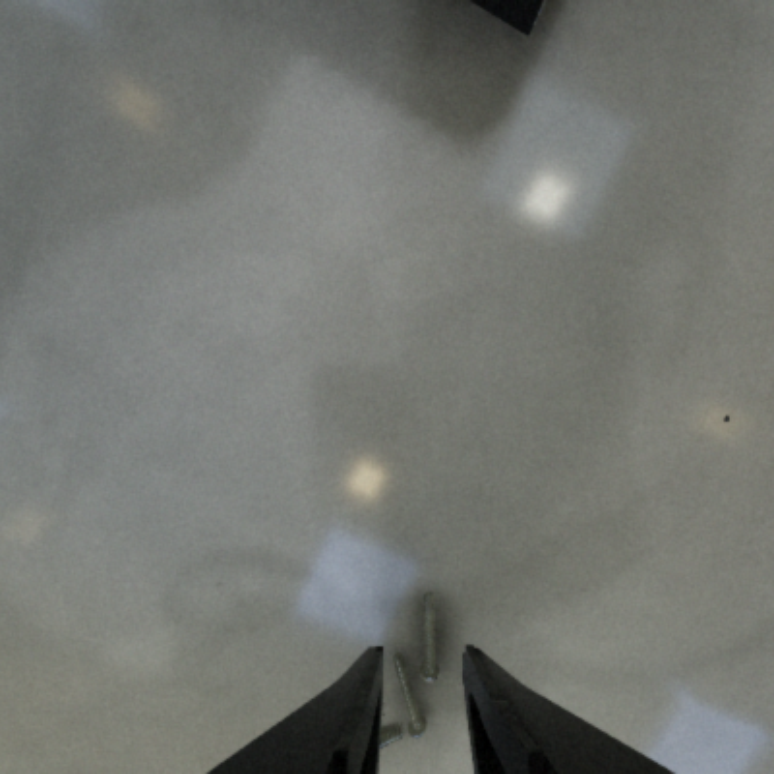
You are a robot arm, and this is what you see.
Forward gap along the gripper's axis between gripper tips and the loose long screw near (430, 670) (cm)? Roughly 1.6cm.
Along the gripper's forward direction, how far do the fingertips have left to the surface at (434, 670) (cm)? Roughly 1.7cm.
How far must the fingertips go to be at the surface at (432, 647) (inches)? Roughly 0.6in.
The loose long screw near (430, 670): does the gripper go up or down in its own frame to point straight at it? Down.
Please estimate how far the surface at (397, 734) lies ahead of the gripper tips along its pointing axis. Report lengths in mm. Roughly 23mm.
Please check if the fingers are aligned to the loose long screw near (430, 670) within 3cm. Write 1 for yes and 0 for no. 1
